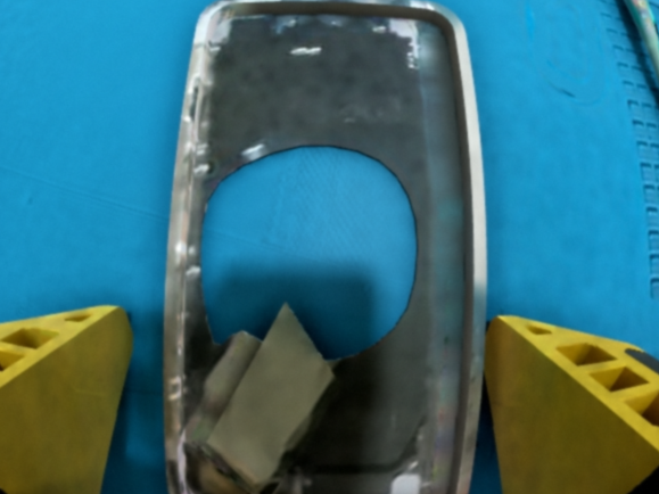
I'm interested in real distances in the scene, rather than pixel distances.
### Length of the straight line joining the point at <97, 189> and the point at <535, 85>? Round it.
14 centimeters

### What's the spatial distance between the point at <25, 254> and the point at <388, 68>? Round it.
12 centimeters

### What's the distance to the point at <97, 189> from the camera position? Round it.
10 centimeters

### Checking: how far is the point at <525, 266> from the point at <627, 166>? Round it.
6 centimeters

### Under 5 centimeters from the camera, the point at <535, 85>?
No

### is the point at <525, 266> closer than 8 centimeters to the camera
No

